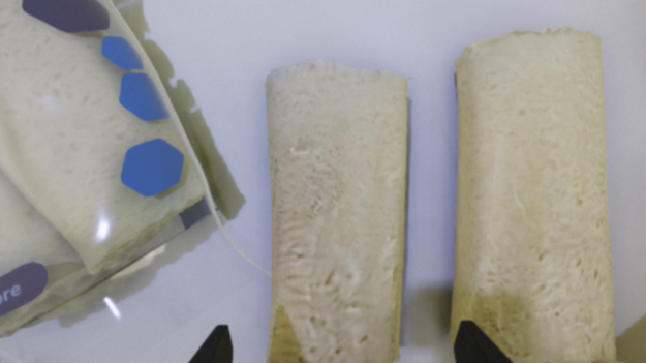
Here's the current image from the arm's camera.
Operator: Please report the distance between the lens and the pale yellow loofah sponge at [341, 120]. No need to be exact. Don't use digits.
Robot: Sixteen centimetres
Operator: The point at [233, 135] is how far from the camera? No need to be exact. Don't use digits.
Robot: Twenty centimetres
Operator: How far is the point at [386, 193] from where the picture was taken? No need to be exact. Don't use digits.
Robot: Seventeen centimetres
